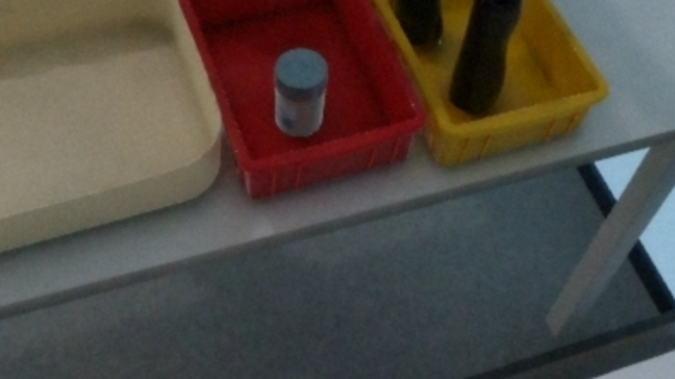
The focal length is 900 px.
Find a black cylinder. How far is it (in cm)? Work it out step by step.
Location: (486, 55)
Edge pixels: (463, 37), (507, 47)
Span in the image = sqrt((507 - 463)**2 + (47 - 37)**2) = 45 px
Real span ~ 4.3 cm
Depth = focal length * real span / span in the image = 900 * 4.3 / 45 = 86.0 cm
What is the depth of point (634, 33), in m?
1.026
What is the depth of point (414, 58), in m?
0.874
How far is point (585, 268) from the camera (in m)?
1.423
